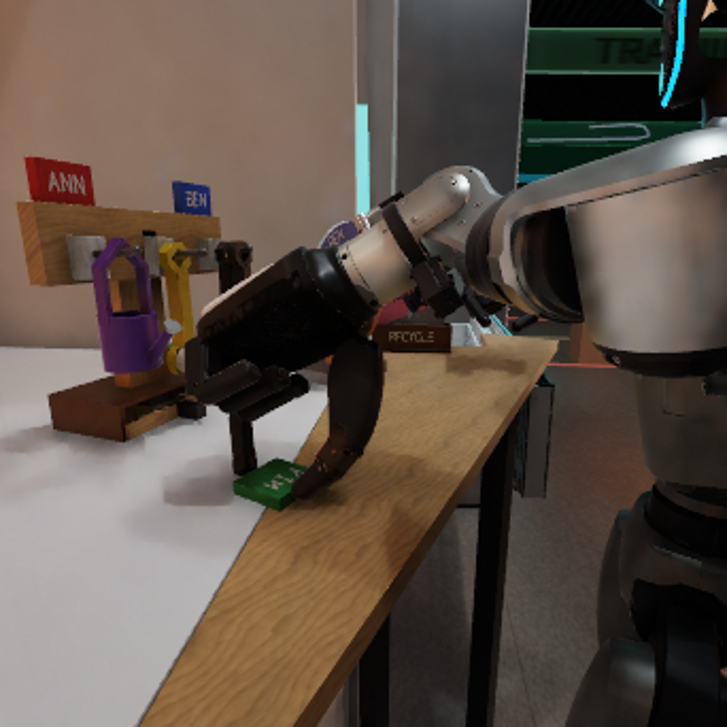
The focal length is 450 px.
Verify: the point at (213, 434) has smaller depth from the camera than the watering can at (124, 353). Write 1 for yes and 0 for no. 0
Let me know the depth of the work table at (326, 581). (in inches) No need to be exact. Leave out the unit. 10
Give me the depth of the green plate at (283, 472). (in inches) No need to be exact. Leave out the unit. 14
